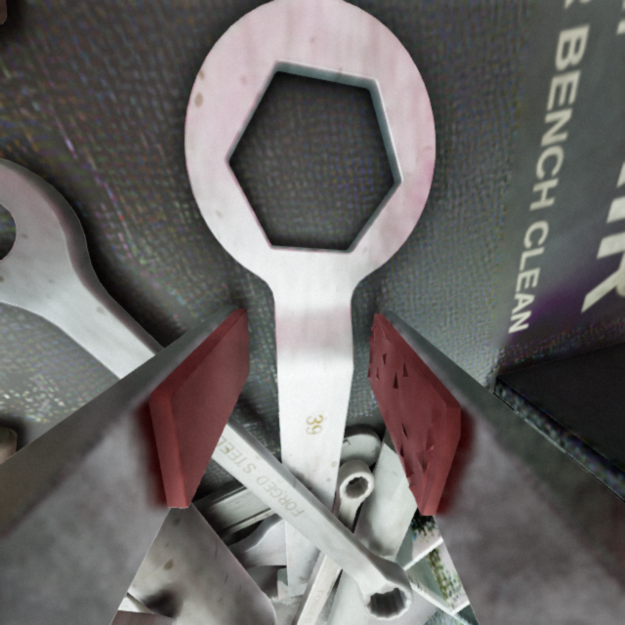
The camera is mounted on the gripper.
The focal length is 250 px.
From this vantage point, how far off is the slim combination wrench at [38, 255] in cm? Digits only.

5.5

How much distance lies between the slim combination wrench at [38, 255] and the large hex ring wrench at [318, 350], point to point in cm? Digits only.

6.8

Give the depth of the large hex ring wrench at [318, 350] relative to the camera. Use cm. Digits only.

7.4

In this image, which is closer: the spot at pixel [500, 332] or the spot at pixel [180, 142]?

spot at pixel [180, 142]

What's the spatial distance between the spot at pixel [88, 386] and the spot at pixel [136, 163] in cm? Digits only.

6.7

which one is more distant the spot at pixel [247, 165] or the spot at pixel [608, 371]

spot at pixel [608, 371]

